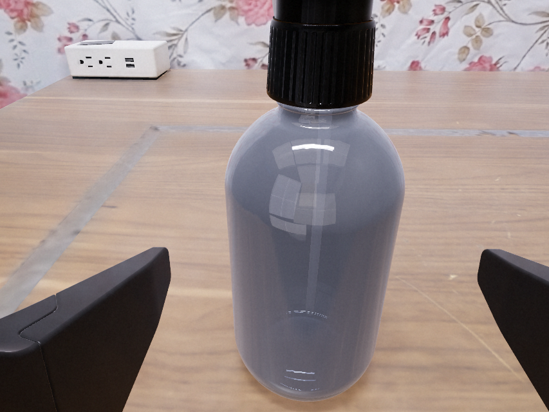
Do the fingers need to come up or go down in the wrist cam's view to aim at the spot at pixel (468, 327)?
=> Down.
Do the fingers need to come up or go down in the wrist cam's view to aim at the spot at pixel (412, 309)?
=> Down.
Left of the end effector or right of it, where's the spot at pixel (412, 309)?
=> Right.
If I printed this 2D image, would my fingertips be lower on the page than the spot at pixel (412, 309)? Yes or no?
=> No.
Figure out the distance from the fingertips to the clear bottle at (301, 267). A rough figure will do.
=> 1 cm.
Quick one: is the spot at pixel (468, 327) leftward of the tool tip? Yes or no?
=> No.
